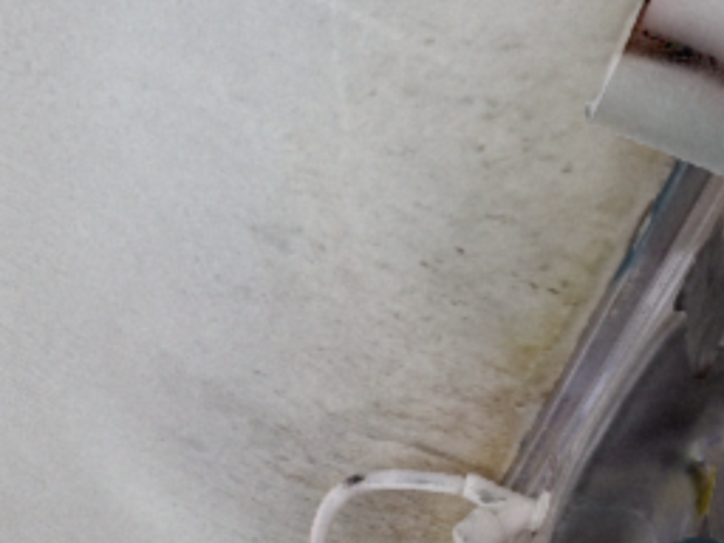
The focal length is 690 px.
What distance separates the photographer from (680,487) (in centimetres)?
55.9

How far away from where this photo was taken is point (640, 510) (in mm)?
585

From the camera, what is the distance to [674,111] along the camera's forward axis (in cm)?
34.3

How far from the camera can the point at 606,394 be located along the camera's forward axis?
1.916 feet

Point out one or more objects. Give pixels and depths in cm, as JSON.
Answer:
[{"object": "tap spout", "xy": [403, 476], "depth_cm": 68.5}]

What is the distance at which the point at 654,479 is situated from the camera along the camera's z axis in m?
0.577

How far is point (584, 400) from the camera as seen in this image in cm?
63.1

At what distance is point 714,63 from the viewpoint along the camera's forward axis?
32.0cm

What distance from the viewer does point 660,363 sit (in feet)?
1.718
